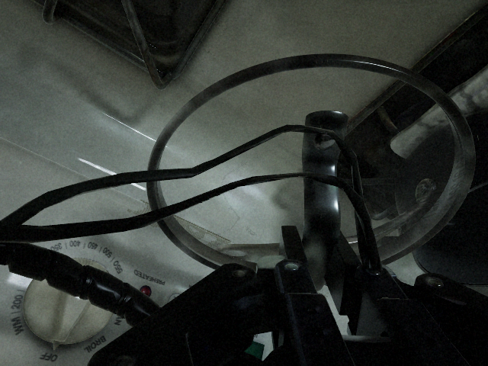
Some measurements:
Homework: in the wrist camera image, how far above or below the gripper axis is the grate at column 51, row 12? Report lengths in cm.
Looks like 12.8 cm up.
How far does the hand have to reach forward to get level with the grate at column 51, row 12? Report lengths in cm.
Still 14.4 cm.
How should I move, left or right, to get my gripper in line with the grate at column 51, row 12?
Left!
